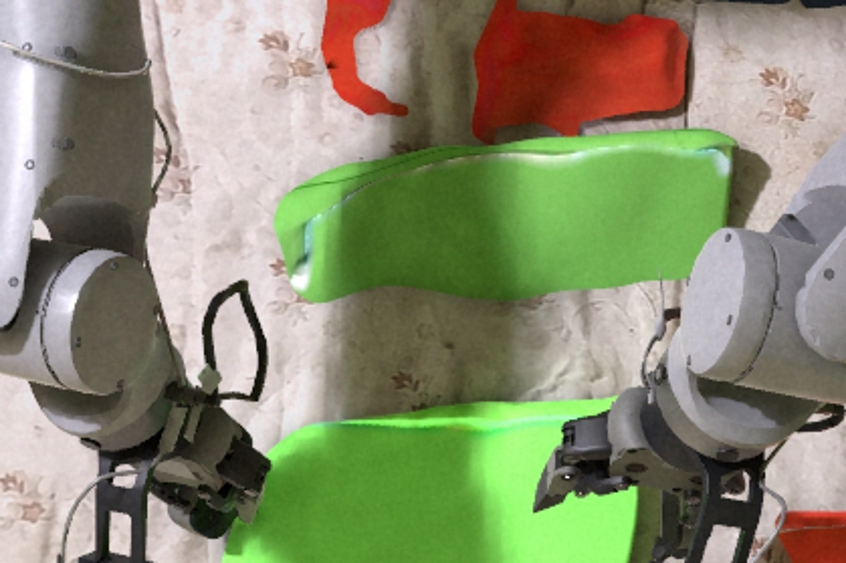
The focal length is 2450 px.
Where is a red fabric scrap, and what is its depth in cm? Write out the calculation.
Position in the image: (622, 79)
Endpoints: (476, 71), (684, 78)
Size in the image = sqrt((684 - 476)^2 + (78 - 71)^2) = 208 px
Real size ≈ 13.5 cm
Depth = focal length * real size / size in the image = 2450 * 13.5 / 208 = 159.0 cm
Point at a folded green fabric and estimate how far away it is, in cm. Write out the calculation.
Position in the image: (550, 196)
Endpoints: (278, 239), (728, 202)
Size in the image = sqrt((728 - 278)^2 + (239 - 202)^2) = 452 px
Real size ≈ 28.9 cm
Depth = focal length * real size / size in the image = 2450 * 28.9 / 452 = 156.6 cm
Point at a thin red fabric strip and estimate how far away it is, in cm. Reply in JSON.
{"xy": [348, 83], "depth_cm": 159.7}
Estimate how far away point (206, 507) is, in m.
1.50
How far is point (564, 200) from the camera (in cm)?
154.5
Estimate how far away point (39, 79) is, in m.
1.26
